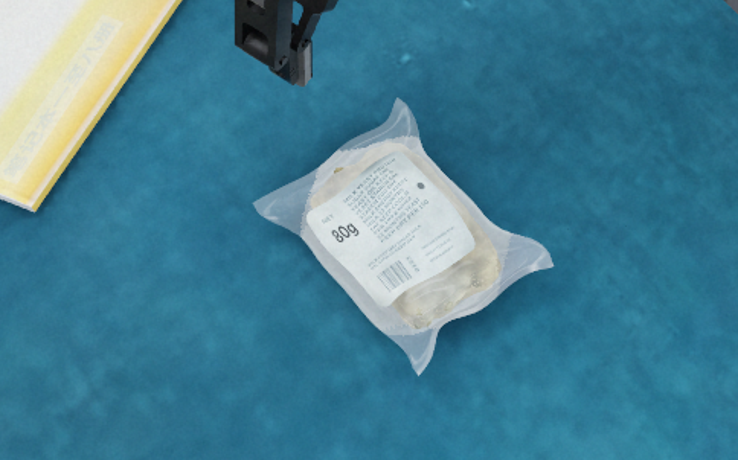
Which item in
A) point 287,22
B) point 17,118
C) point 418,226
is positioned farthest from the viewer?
point 17,118

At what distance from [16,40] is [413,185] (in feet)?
0.889

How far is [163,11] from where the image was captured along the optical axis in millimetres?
634

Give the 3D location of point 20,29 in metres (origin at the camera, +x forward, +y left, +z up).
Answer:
(0.621, 0.217, 0.125)

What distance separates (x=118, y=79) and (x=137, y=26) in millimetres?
40

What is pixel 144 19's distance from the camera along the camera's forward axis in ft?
2.068

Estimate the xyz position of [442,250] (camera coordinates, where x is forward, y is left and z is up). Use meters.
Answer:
(0.532, -0.040, -0.011)

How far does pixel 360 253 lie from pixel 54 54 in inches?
9.43

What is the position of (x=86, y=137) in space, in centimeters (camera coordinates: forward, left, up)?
(60.5, 17.1, 5.6)

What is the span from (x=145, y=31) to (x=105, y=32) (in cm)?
2.4

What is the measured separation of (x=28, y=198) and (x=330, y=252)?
183 mm

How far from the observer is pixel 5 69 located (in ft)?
2.002

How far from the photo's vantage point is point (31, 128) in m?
0.596

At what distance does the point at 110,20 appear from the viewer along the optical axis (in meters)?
0.628

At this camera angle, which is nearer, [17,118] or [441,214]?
[441,214]

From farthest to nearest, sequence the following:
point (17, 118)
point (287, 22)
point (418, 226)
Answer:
point (17, 118) > point (418, 226) > point (287, 22)

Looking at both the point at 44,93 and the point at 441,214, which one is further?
the point at 44,93

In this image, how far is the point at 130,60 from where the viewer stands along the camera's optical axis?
618 millimetres

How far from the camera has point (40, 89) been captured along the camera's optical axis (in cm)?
60.6

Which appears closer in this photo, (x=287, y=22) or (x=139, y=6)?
(x=287, y=22)

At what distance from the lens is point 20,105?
0.601 m

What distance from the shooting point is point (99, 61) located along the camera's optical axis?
0.616 metres

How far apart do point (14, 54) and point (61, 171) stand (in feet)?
0.277
